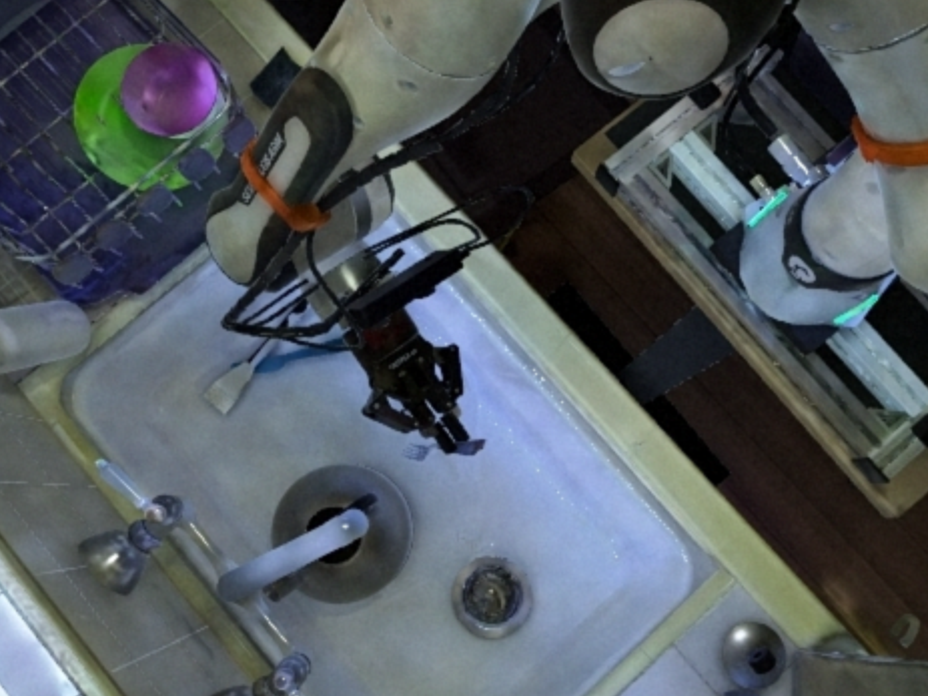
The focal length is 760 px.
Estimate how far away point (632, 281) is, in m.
1.92
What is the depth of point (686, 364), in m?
1.33
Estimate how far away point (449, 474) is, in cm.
111.1
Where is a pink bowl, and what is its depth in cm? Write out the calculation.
Location: (167, 81)
Edges: (120, 90), (218, 90)
Size in the image = 218 - 120 = 98 px
True size ≈ 10.8 cm
Depth = focal length · true size / size in the image = 760 · 10.8 / 98 = 83.8 cm
